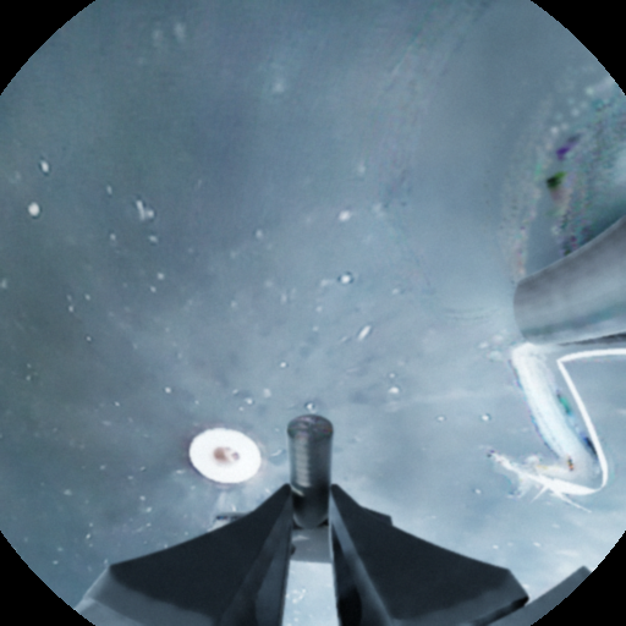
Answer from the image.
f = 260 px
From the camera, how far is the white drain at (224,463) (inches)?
About 7.4 in from the camera.
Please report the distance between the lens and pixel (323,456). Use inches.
It's roughly 2.7 in from the lens.
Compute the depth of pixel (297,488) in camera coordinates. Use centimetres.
Approximately 7.3 cm.
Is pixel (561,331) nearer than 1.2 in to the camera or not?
nope
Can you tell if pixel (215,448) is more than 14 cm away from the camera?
yep
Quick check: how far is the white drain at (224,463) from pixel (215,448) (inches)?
I get 0.8 in.
